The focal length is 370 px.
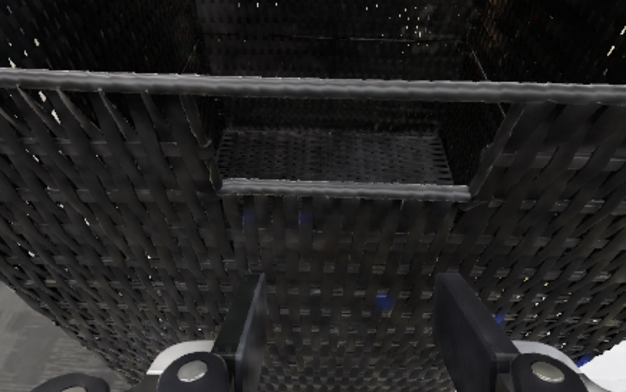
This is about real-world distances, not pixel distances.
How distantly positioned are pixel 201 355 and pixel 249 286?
1.23 inches

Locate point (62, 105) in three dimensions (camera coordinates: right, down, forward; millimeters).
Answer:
(-67, -25, 99)

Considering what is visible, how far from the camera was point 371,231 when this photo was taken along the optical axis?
0.144m

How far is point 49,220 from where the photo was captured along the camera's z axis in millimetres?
145

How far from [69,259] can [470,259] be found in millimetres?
167

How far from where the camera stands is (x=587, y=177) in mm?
109

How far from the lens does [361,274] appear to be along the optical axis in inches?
6.61

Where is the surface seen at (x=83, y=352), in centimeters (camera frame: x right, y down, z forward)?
(-70.5, 46.7, 126.0)

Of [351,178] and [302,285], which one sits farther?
[351,178]

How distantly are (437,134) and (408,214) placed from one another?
1.376ft

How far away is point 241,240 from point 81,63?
165mm

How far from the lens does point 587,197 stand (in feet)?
0.385

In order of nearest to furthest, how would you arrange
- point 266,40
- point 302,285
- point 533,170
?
point 533,170
point 302,285
point 266,40

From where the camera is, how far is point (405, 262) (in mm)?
160

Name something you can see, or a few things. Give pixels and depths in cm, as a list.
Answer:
- black bin (348, 283): 17.6 cm

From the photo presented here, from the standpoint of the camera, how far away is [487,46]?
1.152 feet

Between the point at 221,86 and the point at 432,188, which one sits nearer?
the point at 221,86

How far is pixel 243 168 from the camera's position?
1.597 ft
